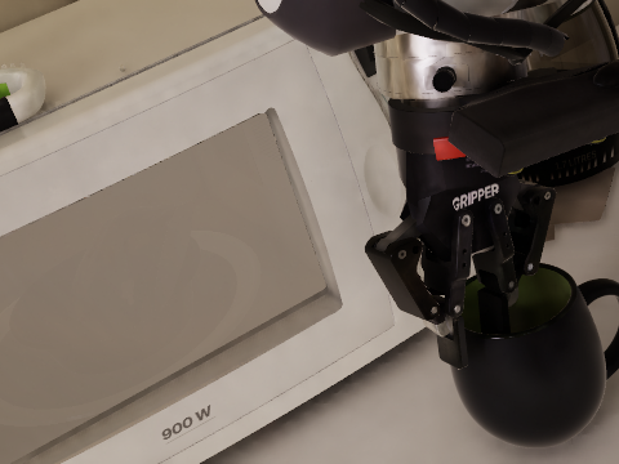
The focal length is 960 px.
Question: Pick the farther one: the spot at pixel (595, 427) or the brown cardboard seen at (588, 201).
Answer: The brown cardboard seen at (588, 201) is further away.

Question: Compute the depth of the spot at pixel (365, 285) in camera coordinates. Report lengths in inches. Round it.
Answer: I'd say 30 in.

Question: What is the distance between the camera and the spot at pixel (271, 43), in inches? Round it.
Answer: Around 26 in.

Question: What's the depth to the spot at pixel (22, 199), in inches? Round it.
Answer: Estimated at 25 in.

